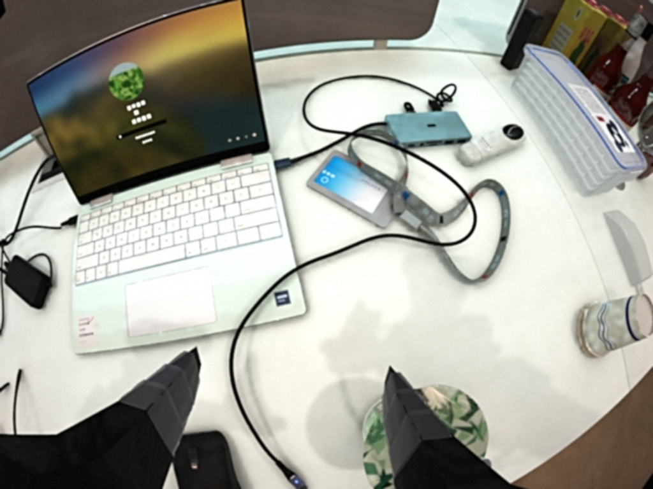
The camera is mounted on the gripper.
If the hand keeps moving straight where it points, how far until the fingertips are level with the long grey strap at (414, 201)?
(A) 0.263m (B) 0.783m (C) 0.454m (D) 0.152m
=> A
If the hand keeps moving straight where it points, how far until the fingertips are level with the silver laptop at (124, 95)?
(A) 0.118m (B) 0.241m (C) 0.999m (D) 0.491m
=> B
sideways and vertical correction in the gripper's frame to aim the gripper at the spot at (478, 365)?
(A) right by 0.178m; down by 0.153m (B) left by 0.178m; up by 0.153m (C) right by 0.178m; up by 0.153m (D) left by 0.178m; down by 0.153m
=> A
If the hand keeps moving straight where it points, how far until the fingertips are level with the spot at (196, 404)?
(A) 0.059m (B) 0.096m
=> B
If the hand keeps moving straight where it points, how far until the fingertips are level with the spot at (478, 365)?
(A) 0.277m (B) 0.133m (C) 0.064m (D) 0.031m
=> B
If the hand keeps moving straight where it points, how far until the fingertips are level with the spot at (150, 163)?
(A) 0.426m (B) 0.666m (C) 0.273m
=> C
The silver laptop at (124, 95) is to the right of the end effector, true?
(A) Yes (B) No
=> B
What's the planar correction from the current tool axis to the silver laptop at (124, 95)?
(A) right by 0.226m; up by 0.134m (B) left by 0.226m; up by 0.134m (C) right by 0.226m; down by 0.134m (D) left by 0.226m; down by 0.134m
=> B
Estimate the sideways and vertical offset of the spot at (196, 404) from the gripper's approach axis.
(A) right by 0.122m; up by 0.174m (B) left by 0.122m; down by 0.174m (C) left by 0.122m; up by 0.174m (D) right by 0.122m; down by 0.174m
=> B
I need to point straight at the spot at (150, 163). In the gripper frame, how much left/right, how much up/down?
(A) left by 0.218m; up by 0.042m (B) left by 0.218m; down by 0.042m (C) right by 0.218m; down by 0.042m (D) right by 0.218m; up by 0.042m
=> A
